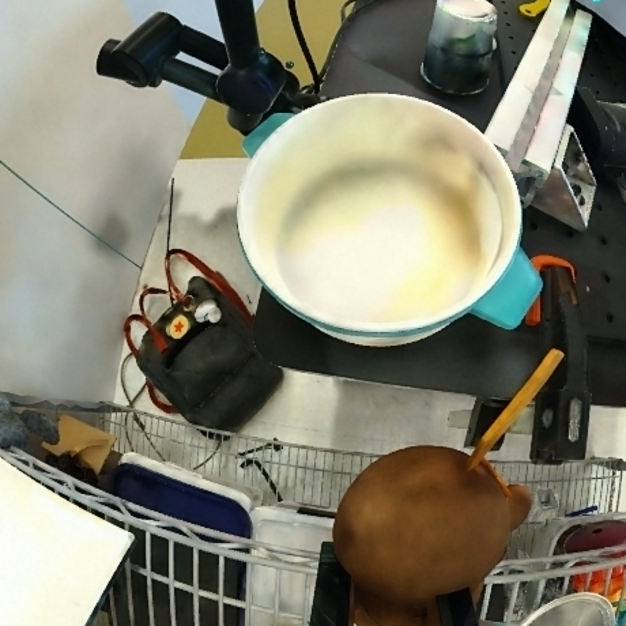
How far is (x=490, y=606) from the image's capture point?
1.723 feet

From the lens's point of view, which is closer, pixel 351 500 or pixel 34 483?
pixel 351 500

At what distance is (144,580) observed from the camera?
0.56 metres

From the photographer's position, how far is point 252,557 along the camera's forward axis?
0.21 metres

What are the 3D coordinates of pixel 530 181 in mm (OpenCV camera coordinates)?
(124, -78, 181)

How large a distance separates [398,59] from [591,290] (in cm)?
23.3

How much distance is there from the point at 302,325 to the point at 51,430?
0.37 meters

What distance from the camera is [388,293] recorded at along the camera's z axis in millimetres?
197

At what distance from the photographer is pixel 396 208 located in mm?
210

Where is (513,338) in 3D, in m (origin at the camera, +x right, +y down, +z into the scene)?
(0.110, 0.014, 0.183)

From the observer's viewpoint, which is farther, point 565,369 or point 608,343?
point 608,343

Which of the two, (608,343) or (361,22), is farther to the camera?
(361,22)

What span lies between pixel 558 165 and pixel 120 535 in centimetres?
36.5

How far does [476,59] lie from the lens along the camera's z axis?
198 mm

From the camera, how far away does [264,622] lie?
1.823 feet

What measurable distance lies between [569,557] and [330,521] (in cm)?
46.1

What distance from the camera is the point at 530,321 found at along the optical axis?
0.17m
